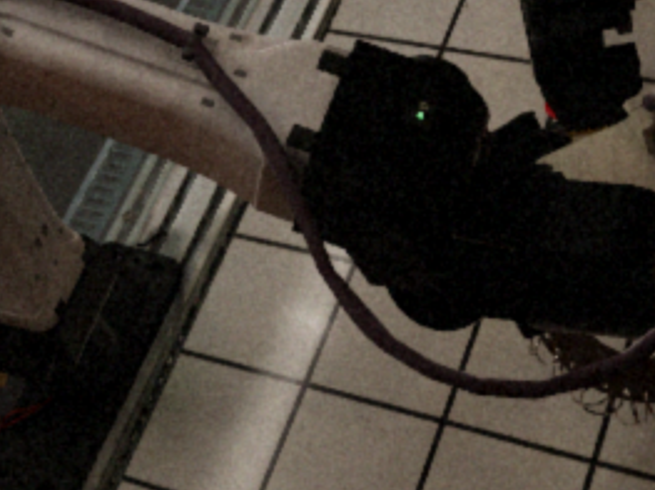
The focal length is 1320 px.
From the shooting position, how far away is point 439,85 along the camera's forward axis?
0.539 m

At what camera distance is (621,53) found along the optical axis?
2.643 ft

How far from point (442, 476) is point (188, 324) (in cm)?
23.4

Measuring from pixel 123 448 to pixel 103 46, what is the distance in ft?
1.508

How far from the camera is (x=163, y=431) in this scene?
915 millimetres

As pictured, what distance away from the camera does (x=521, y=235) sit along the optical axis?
1.800ft

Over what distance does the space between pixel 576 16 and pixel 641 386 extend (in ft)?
0.738

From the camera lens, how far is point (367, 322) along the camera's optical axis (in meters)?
0.500

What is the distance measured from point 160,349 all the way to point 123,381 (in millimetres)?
41

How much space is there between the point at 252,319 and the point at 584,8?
0.321 metres

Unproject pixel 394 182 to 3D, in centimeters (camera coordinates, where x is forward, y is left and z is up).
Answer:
(51.8, -2.6, 2.4)

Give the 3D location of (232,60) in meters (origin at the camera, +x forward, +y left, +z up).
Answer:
(0.533, 0.038, 0.075)

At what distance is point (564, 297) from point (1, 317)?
377 millimetres

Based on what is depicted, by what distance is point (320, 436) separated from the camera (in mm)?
888

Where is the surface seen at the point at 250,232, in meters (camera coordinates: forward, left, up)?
(0.986, 0.058, 0.009)

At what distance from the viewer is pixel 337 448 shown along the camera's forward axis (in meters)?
0.881

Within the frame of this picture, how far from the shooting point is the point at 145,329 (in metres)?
0.943

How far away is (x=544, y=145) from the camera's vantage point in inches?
26.10
